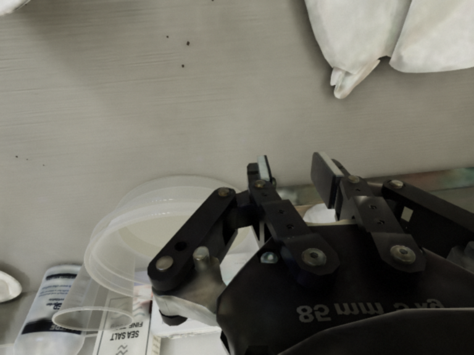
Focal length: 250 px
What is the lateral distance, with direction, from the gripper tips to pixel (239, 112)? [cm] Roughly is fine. left: 3 centimetres
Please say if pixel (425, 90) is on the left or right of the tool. right
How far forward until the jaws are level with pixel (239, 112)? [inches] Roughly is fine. 5 inches
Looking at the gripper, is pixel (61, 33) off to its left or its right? left
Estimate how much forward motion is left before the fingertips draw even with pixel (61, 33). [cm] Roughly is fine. 9 centimetres
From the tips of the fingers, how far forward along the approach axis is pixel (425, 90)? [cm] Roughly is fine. 14 centimetres
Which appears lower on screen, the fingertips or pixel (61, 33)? the fingertips
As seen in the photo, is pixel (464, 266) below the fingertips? yes
